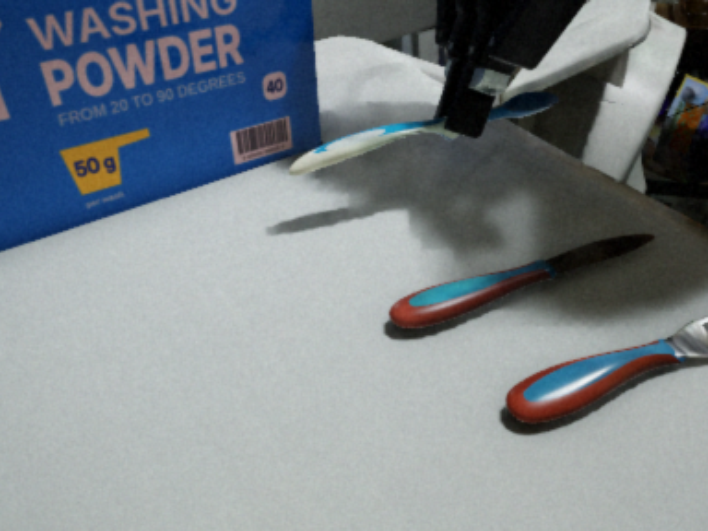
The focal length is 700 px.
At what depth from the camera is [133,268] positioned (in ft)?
1.232

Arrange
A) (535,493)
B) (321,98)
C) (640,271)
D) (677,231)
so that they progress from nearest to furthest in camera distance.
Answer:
(535,493) → (640,271) → (677,231) → (321,98)

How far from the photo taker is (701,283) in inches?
13.52

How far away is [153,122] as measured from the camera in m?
0.402

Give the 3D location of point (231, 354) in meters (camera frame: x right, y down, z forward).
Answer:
(-0.056, 0.041, 0.319)

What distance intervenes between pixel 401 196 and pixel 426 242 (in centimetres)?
5.0

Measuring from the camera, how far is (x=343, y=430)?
0.282 metres

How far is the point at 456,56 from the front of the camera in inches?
15.59

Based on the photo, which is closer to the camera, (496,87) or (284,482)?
(284,482)

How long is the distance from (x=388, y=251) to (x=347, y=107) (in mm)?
184

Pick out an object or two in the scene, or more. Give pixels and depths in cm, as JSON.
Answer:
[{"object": "baby spoon", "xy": [316, 155], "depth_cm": 37.8}]

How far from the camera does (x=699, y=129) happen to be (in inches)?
67.64

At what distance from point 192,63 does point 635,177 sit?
0.866 m

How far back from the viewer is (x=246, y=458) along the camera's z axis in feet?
0.897

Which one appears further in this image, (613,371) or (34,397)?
(34,397)

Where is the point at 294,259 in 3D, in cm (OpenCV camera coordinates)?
(-3.2, -0.3, 37.6)

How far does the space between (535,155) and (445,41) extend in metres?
0.098

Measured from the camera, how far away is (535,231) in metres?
0.386
